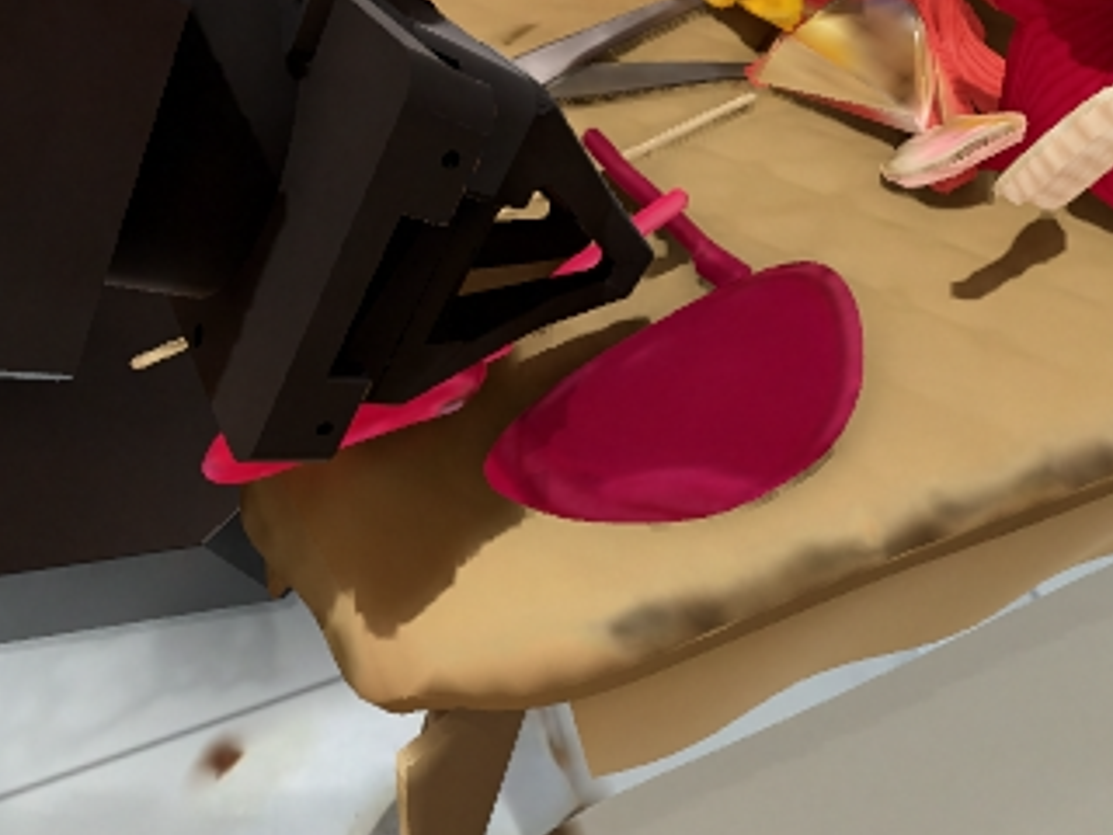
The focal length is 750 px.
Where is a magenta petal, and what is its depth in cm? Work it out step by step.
Location: (732, 401)
Edges: (604, 521), (806, 261)
Span in pixels = sqrt((806 - 604)^2 + (521 - 261)^2) = 329 px
Actual span ≈ 9.0 cm
Depth = focal length * actual span / span in pixels = 750 * 9.0 / 329 = 20.5 cm
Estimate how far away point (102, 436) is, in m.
0.746
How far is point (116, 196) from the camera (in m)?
0.089
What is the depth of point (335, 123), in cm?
9.9
